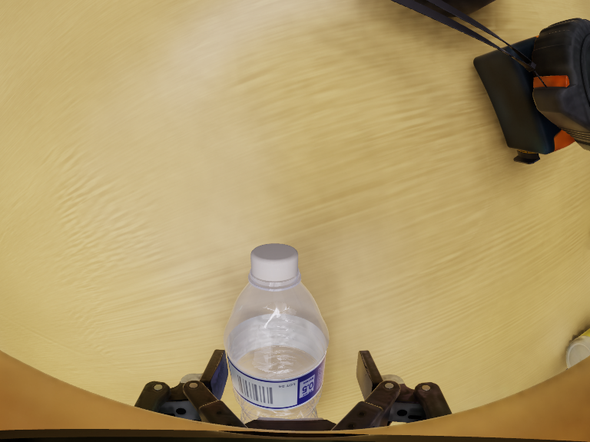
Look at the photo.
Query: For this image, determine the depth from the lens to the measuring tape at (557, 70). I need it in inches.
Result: about 3.3 inches
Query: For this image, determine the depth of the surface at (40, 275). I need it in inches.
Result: about 7.5 inches
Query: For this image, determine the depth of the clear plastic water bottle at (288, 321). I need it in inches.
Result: about 5.5 inches
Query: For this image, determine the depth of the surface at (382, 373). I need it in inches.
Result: about 8.8 inches
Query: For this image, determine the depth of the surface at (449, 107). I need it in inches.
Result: about 6.2 inches
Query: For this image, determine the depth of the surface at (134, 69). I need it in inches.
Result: about 5.8 inches
